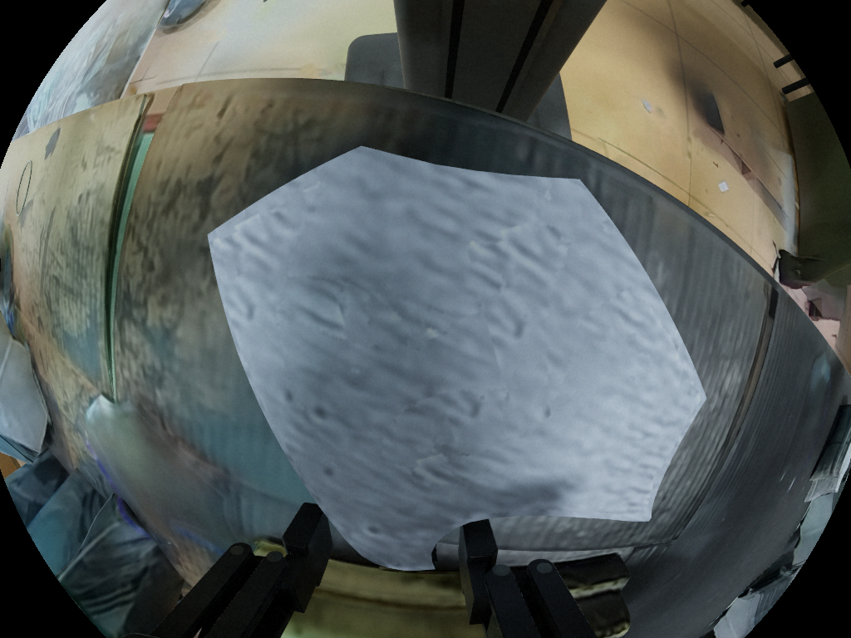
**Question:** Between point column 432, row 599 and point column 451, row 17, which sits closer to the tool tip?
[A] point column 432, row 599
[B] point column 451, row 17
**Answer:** [A]

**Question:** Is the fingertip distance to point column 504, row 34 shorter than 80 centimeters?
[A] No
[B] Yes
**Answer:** [B]

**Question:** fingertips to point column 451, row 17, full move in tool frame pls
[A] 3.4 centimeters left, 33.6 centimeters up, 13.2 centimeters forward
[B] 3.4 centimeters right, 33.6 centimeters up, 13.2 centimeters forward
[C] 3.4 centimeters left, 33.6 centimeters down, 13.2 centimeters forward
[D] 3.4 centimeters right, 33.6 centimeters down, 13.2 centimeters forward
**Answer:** [B]

